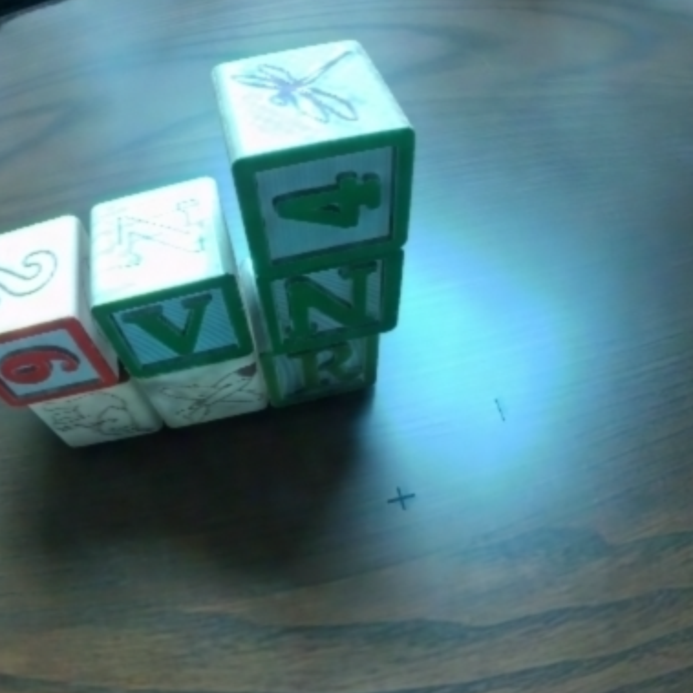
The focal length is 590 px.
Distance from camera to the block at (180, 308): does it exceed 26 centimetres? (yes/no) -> No
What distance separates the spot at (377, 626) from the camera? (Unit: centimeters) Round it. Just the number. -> 13
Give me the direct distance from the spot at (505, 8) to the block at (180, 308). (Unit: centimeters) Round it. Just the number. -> 27
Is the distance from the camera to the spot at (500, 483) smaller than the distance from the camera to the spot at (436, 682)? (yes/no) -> No
